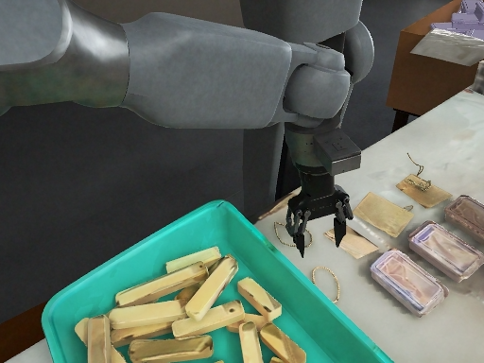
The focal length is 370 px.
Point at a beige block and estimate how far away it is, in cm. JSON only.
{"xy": [194, 312], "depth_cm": 56.8}
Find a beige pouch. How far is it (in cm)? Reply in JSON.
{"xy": [382, 218], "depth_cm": 74.2}
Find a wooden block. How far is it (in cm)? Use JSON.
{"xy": [164, 284], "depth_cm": 61.7}
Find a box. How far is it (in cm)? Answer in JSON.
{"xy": [459, 21], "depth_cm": 122.3}
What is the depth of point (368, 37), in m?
0.72
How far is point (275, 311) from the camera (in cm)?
58.4
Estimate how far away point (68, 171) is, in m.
2.01
